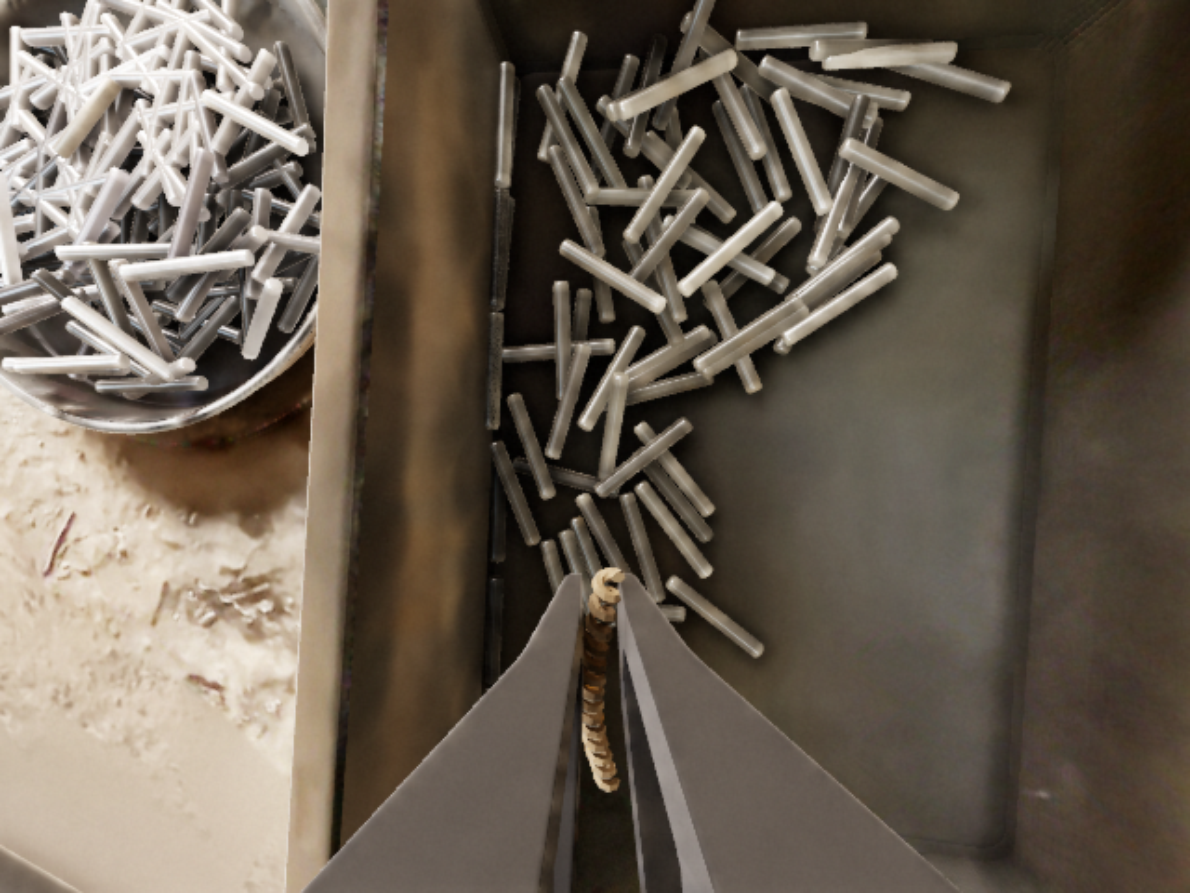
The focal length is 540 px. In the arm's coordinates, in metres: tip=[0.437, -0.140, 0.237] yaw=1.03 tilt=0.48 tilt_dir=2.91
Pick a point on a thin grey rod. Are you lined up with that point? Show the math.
Thin grey rod: at (497, 484)
Where the gripper would land: (638, 499)
Error right in the image ≈ -0.069 m
Error up in the image ≈ 0.008 m
Image right, in the arm's axes = (cos(yaw), sin(yaw)) = (cos(1.03), sin(1.03)) = (0.515, 0.857)
Image up, in the arm's axes = (-sin(yaw), cos(yaw)) = (-0.857, 0.515)
Move = error right × image right + error up × image up = -0.069 × (0.515, 0.857) + 0.008 × (-0.857, 0.515) = (-0.042, -0.055) m
Target = tip + move = (0.437, -0.140) + (-0.042, -0.055) = (0.395, -0.195) m
Distance to move = √((-0.042)² + (-0.055)²) = 0.069 m
Lined up (within 0.02 m)? 0.069 ≥ 0.02, so no
